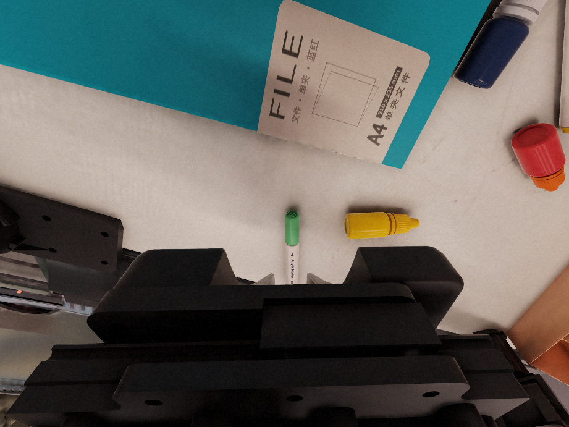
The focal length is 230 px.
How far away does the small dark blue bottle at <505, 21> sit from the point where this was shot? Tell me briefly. It's 10.5 centimetres away.
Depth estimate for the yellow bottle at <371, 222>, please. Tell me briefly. 18.1 centimetres from the camera.
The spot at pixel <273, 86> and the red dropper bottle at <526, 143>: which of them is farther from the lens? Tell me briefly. My answer is the red dropper bottle at <526, 143>.
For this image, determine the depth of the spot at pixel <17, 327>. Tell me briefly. 32.0 centimetres.
